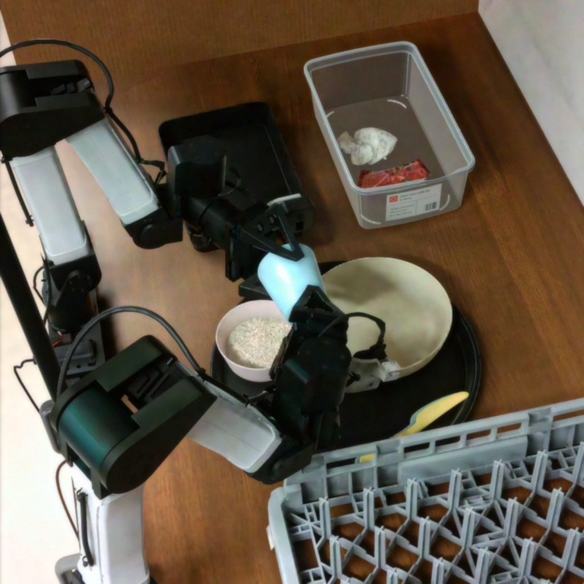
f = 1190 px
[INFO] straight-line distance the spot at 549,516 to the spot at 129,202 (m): 0.64
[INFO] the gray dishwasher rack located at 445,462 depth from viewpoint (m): 1.45
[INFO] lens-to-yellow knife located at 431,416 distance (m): 1.53
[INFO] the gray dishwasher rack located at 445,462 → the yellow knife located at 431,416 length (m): 0.09
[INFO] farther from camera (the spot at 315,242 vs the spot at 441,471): spot at 315,242
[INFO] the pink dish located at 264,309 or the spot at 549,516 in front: spot at 549,516
